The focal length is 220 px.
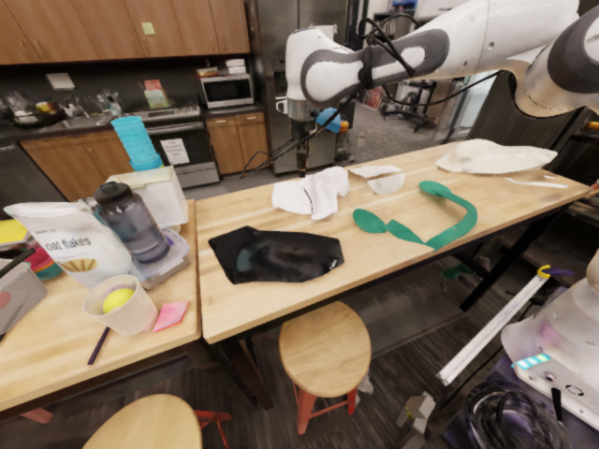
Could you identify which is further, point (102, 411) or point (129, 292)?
point (102, 411)

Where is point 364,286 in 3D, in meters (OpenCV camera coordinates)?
(0.206, 0.198, 0.694)

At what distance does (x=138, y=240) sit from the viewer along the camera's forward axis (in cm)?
53.3

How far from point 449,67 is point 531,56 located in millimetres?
110

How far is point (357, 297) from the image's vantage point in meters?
1.669

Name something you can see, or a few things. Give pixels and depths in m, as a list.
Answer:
- white cloth (299, 199): 0.881 m
- stool (328, 361): 0.736 m
- black cloth (251, 248): 0.684 m
- water bottle (140, 240): 0.536 m

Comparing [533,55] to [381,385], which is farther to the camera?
[381,385]

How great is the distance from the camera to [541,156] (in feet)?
3.197

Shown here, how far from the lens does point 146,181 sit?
61.7 cm

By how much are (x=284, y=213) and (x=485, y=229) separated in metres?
0.695

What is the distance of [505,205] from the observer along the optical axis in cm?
83.0

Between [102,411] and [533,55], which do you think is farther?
[102,411]

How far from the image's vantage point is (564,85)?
0.298 m

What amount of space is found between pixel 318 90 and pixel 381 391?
1.511 m

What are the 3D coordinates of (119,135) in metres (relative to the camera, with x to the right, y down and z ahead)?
(-0.518, -0.257, 0.628)

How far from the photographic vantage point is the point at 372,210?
2.732 ft

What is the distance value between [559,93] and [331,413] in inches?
58.38

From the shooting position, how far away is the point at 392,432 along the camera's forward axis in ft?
3.626
